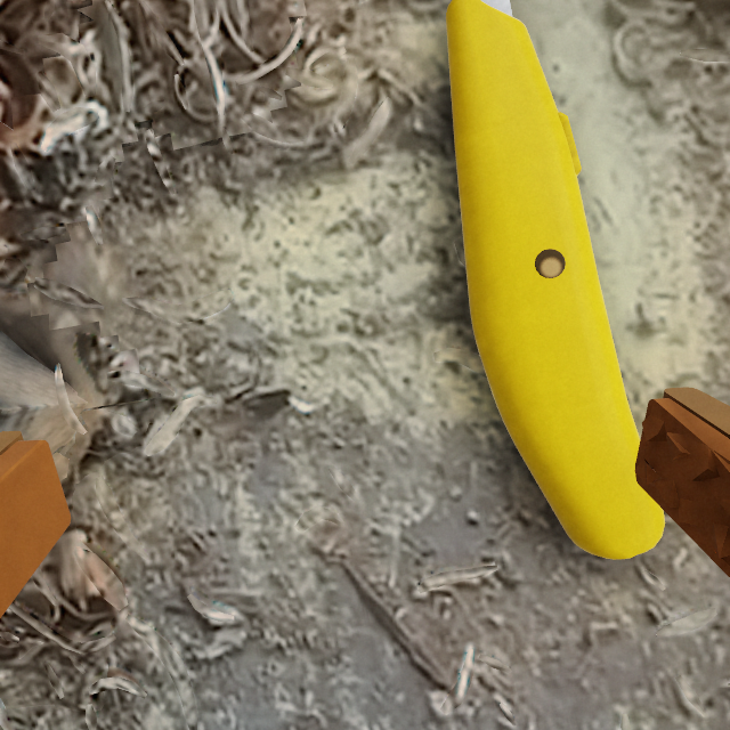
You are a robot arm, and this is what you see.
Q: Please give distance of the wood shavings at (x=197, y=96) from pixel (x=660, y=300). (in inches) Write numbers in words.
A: Five inches.
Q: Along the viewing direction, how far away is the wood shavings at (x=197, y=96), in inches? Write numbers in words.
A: Six inches.
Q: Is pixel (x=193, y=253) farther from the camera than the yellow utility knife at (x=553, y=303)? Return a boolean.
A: True
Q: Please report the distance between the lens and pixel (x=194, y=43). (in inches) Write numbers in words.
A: Six inches.
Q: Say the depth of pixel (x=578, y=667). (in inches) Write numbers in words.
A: Five inches.
